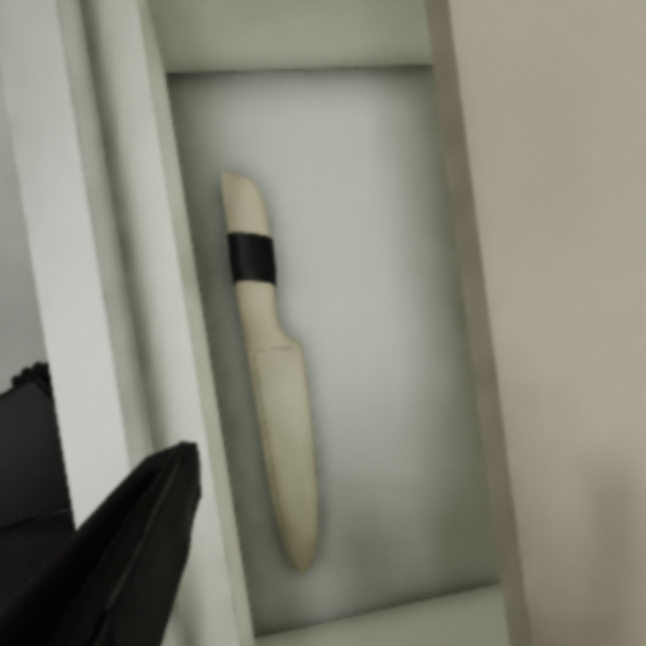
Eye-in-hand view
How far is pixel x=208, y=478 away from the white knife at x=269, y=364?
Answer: 126mm
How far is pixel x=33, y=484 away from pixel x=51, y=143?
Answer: 531mm
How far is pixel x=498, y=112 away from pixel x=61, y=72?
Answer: 115mm
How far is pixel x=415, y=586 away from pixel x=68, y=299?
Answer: 251mm
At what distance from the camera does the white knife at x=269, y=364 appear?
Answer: 345mm
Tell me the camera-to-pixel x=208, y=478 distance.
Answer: 223mm
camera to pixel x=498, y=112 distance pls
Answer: 179mm
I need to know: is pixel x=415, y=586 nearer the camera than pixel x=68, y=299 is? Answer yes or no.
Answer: no
